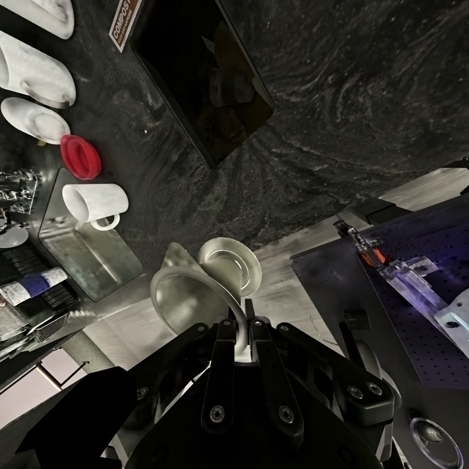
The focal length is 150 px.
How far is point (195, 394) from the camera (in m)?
0.065
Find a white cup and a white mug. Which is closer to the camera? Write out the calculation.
White cup: pixel (44, 124), depth ~ 32.0 cm
White mug: pixel (52, 81), depth ~ 28.0 cm
Depths: 28.0 < 32.0
Answer: white mug
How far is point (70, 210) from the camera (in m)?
0.328
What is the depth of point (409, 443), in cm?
52.3
